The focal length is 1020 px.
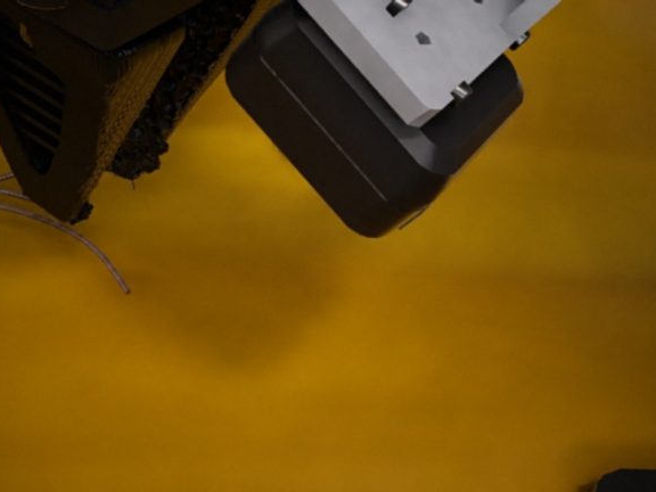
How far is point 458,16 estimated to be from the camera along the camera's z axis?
16.9 cm

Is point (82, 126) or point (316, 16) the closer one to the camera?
point (316, 16)

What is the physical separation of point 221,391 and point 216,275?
3.8 cm

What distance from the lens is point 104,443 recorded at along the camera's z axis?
0.23 meters

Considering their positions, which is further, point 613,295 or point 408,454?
point 613,295

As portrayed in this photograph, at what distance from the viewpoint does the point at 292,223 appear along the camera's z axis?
0.29 metres

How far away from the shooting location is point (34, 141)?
0.24 metres

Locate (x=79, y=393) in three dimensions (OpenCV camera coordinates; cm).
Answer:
(-5.8, 3.5, 23.9)

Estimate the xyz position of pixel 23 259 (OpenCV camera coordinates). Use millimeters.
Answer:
(-79, 3, 266)

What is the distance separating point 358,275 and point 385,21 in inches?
5.19

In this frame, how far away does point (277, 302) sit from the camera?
27.0 centimetres

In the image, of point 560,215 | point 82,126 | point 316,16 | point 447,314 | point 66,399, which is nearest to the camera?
point 316,16

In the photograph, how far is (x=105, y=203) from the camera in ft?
0.94

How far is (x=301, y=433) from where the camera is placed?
24.2 centimetres

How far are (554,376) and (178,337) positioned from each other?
0.10 metres

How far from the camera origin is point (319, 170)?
0.17m

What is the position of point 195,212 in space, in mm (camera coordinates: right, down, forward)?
(-38, -10, 289)

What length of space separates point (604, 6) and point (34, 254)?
0.26 meters

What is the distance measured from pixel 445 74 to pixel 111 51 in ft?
0.20

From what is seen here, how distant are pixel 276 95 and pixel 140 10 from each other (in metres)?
0.03

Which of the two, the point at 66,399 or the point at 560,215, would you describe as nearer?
the point at 66,399

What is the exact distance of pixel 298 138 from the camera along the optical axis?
170 millimetres

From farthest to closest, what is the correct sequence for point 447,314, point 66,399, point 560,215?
point 560,215, point 447,314, point 66,399
